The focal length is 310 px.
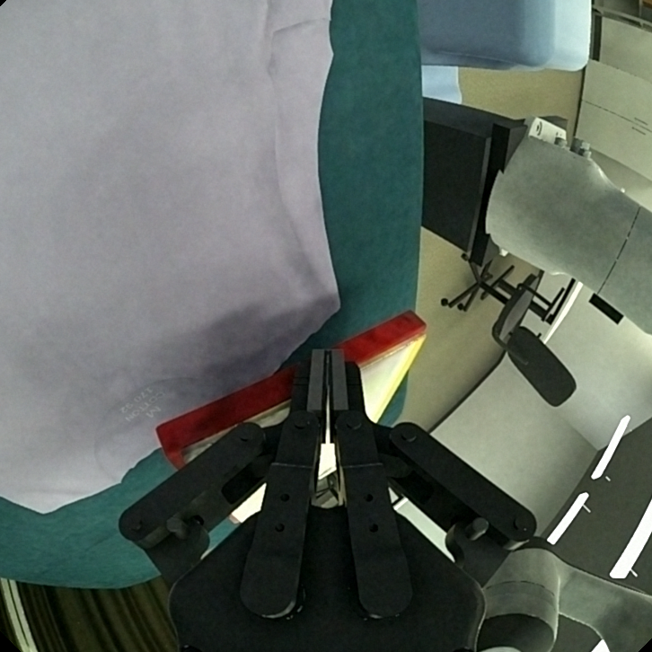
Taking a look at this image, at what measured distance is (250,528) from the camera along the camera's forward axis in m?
0.072

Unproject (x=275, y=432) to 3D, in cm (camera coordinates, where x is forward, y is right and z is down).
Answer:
(10.5, -1.8, 3.7)

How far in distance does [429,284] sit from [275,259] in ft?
6.001

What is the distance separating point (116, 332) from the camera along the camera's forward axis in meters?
0.140

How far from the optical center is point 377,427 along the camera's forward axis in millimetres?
106

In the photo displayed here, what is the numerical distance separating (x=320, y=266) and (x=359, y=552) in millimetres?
166

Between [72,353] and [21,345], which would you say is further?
[72,353]

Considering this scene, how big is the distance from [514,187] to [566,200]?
0.177 ft

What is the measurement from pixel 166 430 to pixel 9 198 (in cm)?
12.0

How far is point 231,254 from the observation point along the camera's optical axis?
156 millimetres

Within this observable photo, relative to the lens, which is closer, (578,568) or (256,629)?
(256,629)

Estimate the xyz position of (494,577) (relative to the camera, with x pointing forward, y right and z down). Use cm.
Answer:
(20.3, 16.2, 24.6)

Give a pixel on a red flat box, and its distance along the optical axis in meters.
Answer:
[267,391], 0.141 meters

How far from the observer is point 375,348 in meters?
0.167

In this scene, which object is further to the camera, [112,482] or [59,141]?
[112,482]

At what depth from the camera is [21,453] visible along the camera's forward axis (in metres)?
0.129

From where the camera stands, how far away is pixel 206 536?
77mm

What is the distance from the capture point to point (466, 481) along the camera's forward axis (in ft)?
0.264
